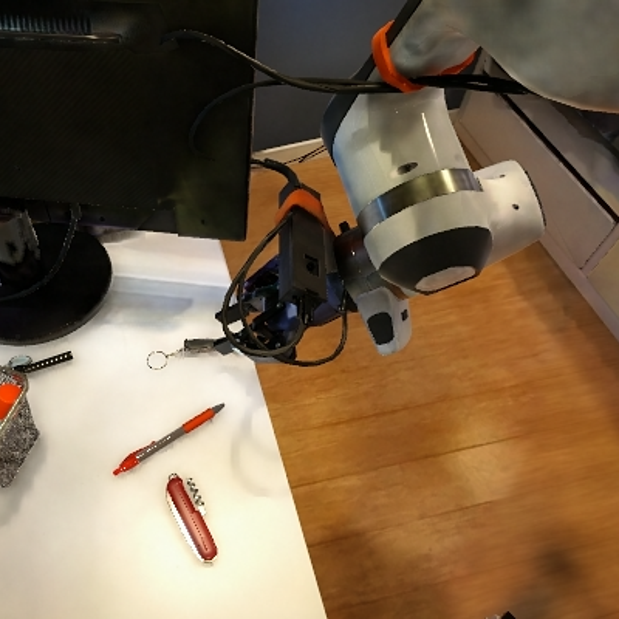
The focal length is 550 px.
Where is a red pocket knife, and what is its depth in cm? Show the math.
Position in the image: (200, 536)
Endpoints: (172, 473), (212, 561)
Size in pixels = √((212 - 172)² + (561 - 473)²) = 97 px
Real size ≈ 9.6 cm
Depth = focal length · real size / size in pixels = 550 · 9.6 / 97 = 54.4 cm
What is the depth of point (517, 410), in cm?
146.1
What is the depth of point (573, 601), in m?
1.20
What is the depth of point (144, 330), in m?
0.70
